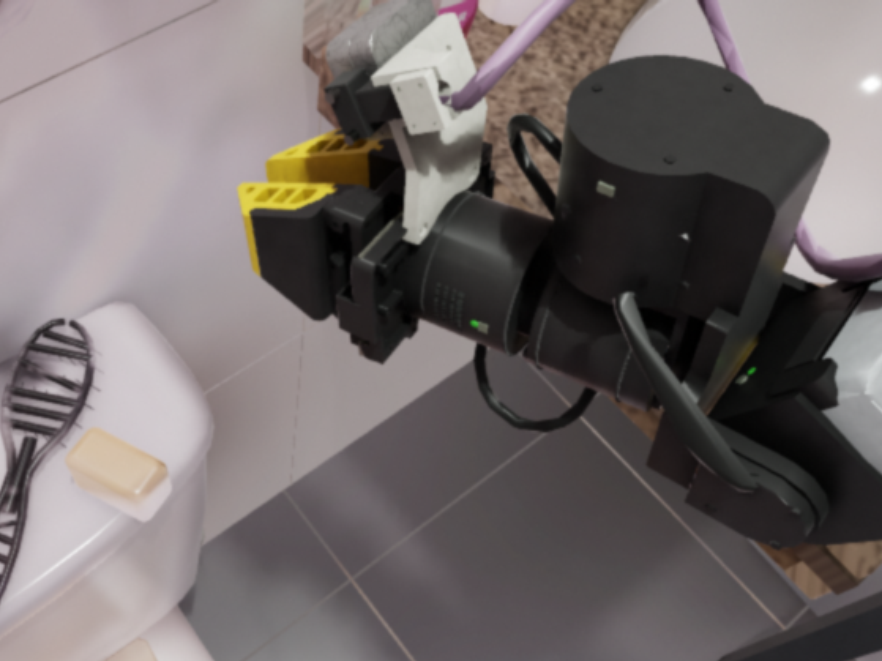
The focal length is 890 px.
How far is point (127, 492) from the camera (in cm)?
55.4
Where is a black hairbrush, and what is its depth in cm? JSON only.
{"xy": [10, 492], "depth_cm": 58.3}
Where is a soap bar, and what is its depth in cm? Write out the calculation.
Location: (108, 461)
Opposite edges: (72, 449), (165, 498)
Size in pixels = sqrt((165 - 72)^2 + (498 - 449)^2) = 105 px
Actual size ≈ 7.0 cm
Distance from the camera = focal length * actual size / size in pixels = 890 * 7.0 / 105 = 59.3 cm
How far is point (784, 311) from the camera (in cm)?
31.8
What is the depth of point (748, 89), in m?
0.265
